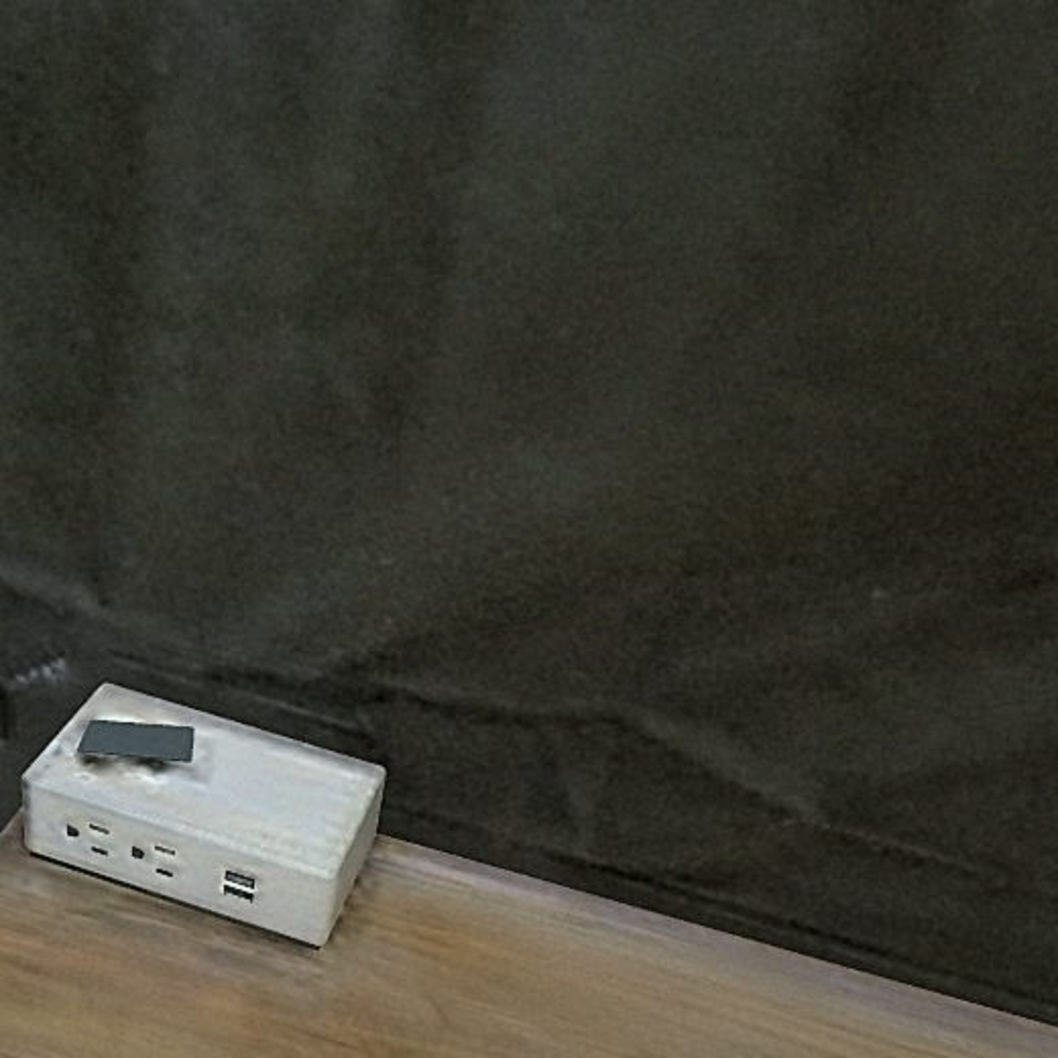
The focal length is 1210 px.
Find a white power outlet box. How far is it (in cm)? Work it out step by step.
Location: (273, 835)
Edge pixels: (38, 756), (361, 862)
Size in the image = sqrt((361 - 38)^2 + (862 - 756)^2) = 340 px
True size: about 14.3 cm
Depth = focal length * true size / size in the image = 1210 * 14.3 / 340 = 50.9 cm
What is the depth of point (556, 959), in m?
0.52
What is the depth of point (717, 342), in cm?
42.9
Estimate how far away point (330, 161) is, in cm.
43.8
